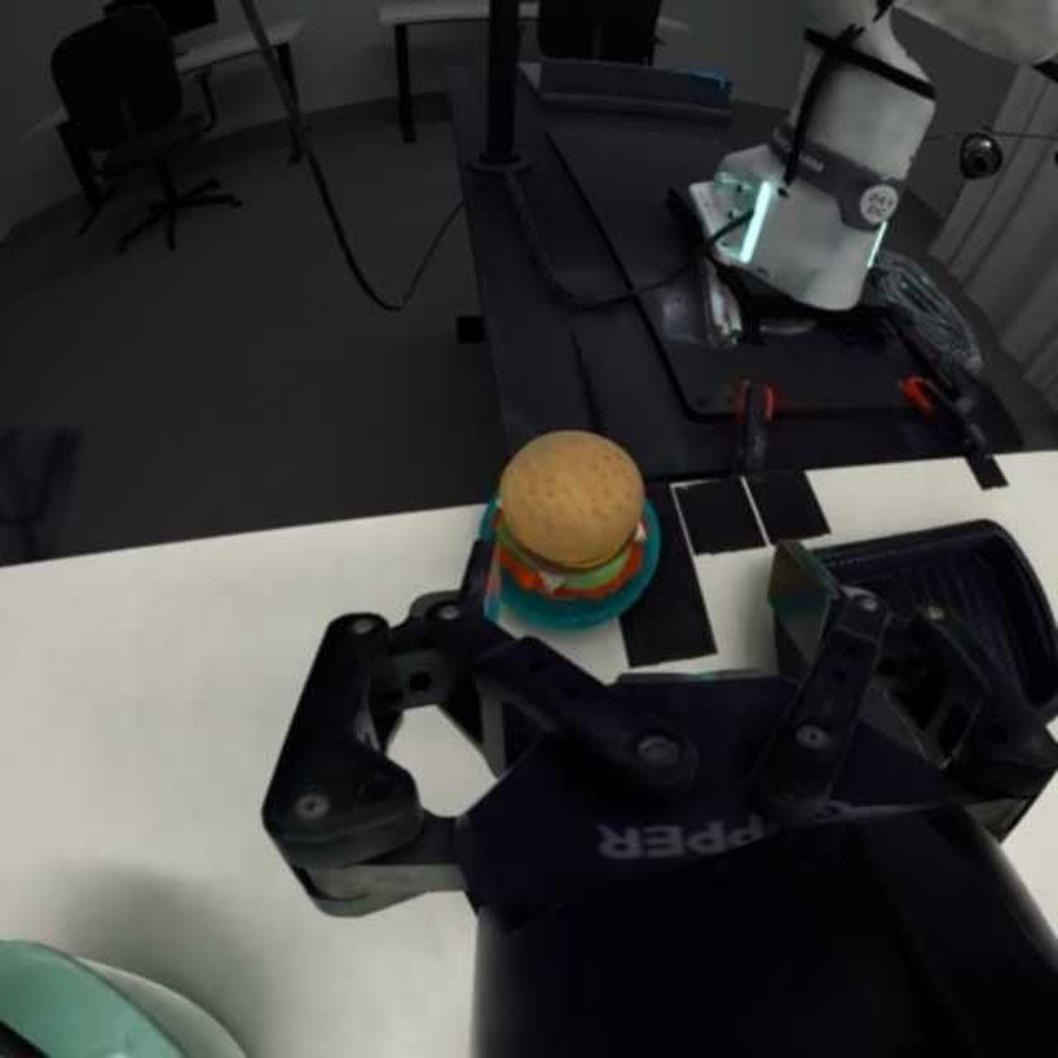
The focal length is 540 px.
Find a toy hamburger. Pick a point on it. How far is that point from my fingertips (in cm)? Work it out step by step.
Where the fingertips would meet: pixel (634, 547), depth: about 17.0 cm
Toy hamburger: pixel (587, 546), depth: about 22.9 cm
Forward = object depth - fingertip depth = 22.9 - 17.0 = 5.9 cm
Right of the fingertips: about -0.9 cm
Down from the fingertips: about 0.1 cm
Straight-line distance = sqrt(forward^2 + right^2 + down^2) = sqrt(5.9^2 + (-0.9)^2 + 0.1^2) = 6.0 cm
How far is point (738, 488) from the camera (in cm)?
32.2
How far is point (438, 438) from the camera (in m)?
1.285
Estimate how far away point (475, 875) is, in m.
0.063
